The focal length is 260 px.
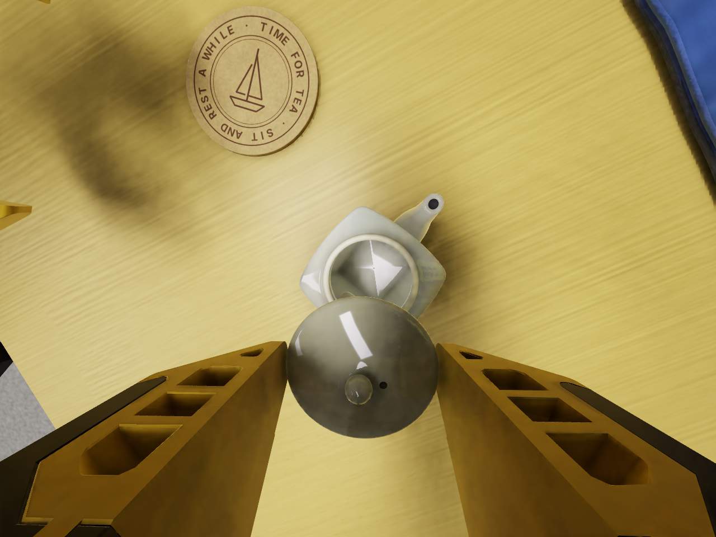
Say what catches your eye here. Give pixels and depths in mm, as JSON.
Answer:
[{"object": "teapot lid", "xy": [365, 386], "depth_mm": 76}, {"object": "white square teapot", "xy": [411, 267], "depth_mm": 124}, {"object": "round coaster", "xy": [242, 77], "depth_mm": 182}]

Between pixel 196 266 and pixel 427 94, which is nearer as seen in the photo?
pixel 427 94

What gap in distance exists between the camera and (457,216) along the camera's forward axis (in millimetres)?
188

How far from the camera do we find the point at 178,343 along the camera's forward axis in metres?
0.214

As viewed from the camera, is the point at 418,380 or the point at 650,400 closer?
the point at 418,380

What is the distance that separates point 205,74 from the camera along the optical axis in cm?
18.3

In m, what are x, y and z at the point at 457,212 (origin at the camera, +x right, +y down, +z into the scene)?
(0.072, -0.040, 0.188)

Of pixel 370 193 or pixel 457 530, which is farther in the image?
pixel 457 530

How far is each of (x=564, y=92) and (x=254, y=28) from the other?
8.45 inches

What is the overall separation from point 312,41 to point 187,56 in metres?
0.092

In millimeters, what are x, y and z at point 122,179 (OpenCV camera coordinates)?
(-183, -69, 201)

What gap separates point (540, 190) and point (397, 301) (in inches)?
5.07

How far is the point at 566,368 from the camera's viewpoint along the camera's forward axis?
0.641 feet

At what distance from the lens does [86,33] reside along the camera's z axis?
19.1 cm

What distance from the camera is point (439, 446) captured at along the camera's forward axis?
0.687 ft

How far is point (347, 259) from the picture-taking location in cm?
19.1

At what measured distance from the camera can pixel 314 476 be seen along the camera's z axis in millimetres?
220

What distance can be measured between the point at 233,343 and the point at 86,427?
0.177 m
